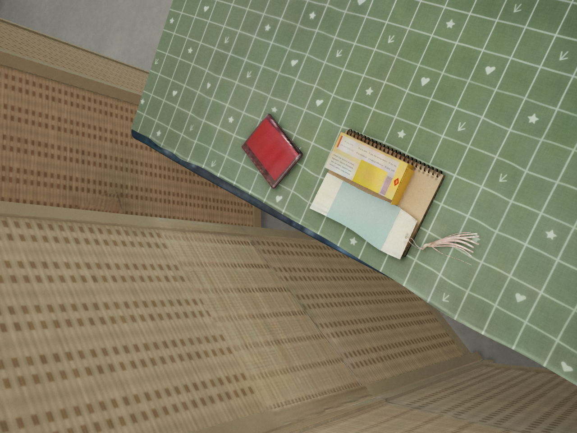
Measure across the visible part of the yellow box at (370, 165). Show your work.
Real size: about 6.7 cm
Edge pixels: (361, 185), (378, 149)
Size in pixels = sqrt((378 - 361)^2 + (185 - 149)^2) = 40 px
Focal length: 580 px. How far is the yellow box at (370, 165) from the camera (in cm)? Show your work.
Depth = focal length * real size / size in pixels = 580 * 6.7 / 40 = 97.2 cm
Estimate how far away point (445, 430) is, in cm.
88.8
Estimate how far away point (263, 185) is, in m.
1.160
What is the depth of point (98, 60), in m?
1.911
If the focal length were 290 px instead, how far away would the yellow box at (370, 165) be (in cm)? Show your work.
Depth = focal length * real size / size in pixels = 290 * 6.7 / 40 = 48.6 cm
